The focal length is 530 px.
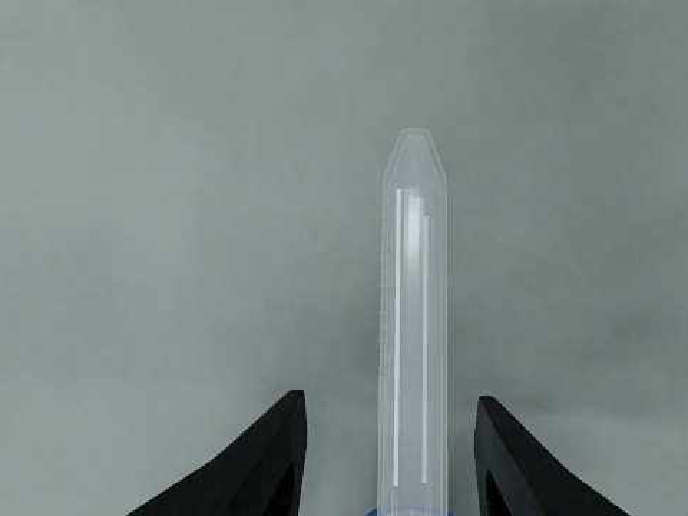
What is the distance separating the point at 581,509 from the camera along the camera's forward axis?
6.6 cm

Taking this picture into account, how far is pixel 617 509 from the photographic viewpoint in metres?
0.066

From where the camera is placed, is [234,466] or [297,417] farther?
[297,417]

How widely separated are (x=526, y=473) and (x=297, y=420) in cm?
4.6

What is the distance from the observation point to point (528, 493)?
73 millimetres

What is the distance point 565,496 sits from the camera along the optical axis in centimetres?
6.9

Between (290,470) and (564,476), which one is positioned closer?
(564,476)

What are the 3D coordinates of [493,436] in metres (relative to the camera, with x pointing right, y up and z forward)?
(0.026, -0.032, 0.093)

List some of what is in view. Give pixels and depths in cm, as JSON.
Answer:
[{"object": "blue capped tube", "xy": [410, 392], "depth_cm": 11.5}]

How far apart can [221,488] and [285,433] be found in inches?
0.93

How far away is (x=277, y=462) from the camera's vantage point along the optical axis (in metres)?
0.090

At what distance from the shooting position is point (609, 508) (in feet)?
0.218

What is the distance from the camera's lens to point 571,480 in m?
0.073

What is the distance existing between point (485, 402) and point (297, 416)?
37 millimetres

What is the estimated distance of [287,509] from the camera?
0.327 feet

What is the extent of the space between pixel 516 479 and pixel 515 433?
0.012 metres

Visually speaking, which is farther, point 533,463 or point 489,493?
point 489,493

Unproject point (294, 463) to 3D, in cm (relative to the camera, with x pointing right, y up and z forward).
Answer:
(-1.0, -4.0, 10.4)
